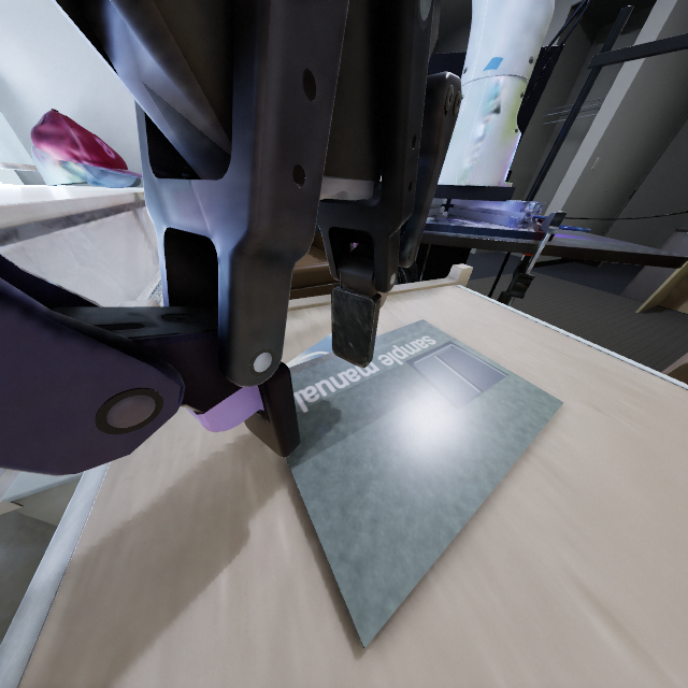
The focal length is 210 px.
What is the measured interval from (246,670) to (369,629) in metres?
0.03

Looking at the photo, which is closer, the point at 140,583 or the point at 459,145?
the point at 140,583

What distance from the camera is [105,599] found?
0.202 feet

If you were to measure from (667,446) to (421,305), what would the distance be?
175 millimetres

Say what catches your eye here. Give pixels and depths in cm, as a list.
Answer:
- grey booklet (402, 485): 8.5 cm

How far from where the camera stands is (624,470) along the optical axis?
0.321 feet

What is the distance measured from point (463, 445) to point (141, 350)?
0.12m

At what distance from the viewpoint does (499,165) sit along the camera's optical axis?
1.296 feet

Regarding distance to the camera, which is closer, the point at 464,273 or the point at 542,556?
the point at 542,556

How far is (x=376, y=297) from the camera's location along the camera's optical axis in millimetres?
84

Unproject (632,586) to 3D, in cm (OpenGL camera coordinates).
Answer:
(9.4, -7.9, -6.8)

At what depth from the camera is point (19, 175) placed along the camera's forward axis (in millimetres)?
719

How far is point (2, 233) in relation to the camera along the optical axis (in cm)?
20.5

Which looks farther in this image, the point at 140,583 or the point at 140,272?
the point at 140,272

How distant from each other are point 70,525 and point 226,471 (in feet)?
0.16

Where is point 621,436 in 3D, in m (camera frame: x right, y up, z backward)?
(0.149, -0.050, -0.112)

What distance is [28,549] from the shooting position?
167mm

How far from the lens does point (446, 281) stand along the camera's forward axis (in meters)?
0.29
